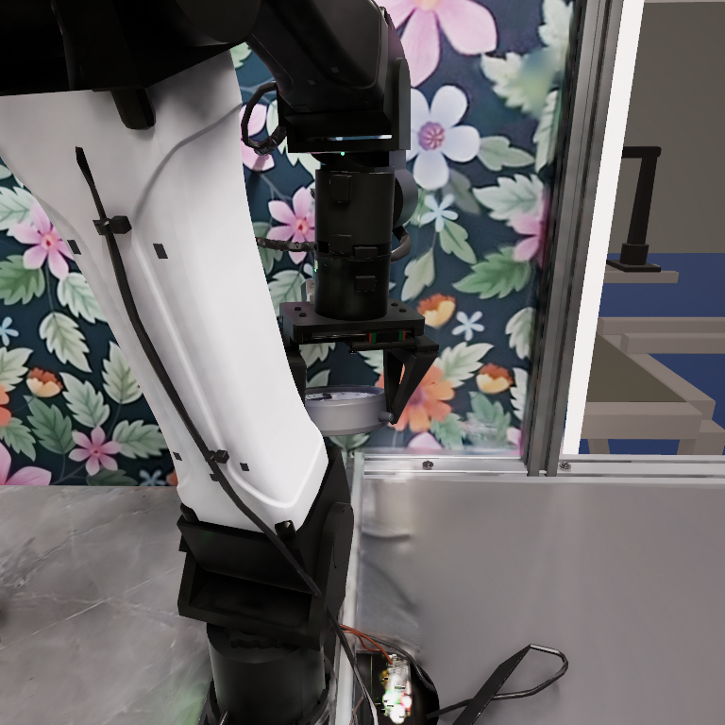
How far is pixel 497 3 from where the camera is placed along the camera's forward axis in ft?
1.534

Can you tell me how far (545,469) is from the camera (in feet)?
1.943

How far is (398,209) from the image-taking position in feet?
1.401

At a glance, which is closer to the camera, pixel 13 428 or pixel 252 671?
pixel 252 671

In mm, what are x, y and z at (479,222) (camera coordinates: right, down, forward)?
(114, -137, 533)

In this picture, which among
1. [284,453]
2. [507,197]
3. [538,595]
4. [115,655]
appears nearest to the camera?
[284,453]

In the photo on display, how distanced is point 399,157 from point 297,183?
4.92 inches

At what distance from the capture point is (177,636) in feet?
1.274

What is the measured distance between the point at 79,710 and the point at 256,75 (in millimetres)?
508

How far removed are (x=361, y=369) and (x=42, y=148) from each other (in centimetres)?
45.6

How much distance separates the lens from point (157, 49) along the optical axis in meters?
0.133

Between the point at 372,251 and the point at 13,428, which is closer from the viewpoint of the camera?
the point at 372,251

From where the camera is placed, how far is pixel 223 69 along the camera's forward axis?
16.5 centimetres

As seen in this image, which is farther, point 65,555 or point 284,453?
point 65,555

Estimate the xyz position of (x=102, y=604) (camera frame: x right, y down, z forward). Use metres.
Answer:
(-0.199, 0.185, 0.417)

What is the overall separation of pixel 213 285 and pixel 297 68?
16.4 cm

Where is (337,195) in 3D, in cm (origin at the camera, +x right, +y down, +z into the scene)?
(-1.7, -11.1, 36.1)

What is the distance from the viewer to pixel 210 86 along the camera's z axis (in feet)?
0.520

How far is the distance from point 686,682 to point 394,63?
43.8cm

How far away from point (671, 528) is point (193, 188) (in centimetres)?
51.8

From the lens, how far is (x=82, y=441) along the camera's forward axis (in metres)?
0.638

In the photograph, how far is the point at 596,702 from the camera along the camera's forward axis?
1.108 ft

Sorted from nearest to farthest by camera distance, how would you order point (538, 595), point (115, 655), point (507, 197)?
1. point (115, 655)
2. point (538, 595)
3. point (507, 197)
